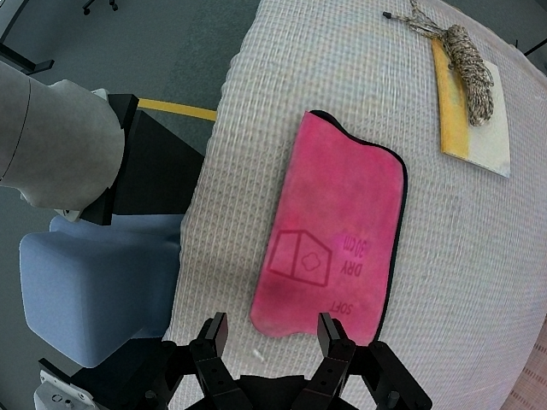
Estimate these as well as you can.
**Is the pink cloth at pixel (331, 226) nearer the camera than point (131, 370), or is it the reverse?**
The pink cloth at pixel (331, 226) is closest.

**Camera-to-point (360, 195) range?**
Roughly 0.238 m.

**Which is more close to camera, point (71, 169) or point (100, 146)?**
point (71, 169)

**Based on this photo, what's the distance between point (44, 95) and the pink cloth at pixel (331, 226)?**
Somewhere around 0.313 m.

**Q: distance between point (71, 169) and point (360, 195)?**
About 0.303 m apart.

**How far away from the viewer does point (346, 274) sit?**
Maybe 0.244 m.

**Estimate the true distance between point (100, 146) and point (311, 277).**
Around 0.272 m, point to point.

